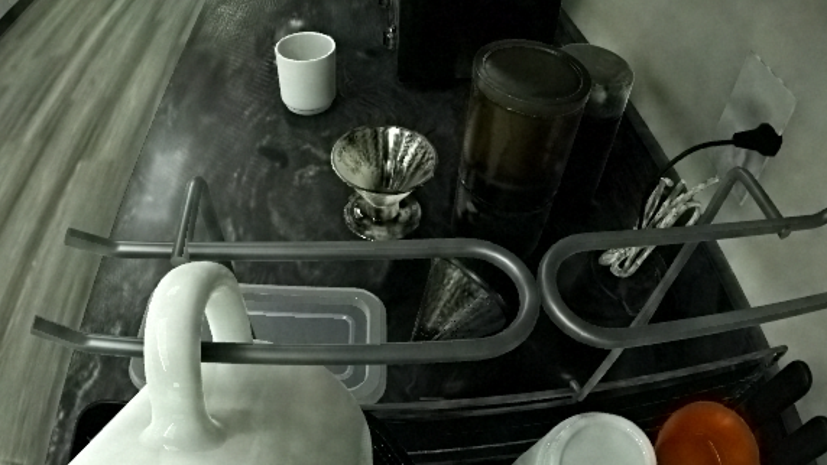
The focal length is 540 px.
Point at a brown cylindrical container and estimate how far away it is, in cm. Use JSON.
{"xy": [524, 83], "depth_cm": 42.8}
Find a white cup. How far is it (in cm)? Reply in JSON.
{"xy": [314, 61], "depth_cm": 67.2}
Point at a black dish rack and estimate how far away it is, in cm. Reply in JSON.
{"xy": [499, 426], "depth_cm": 28.6}
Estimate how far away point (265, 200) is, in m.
0.62
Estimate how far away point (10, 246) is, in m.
1.66
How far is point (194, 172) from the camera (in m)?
0.65
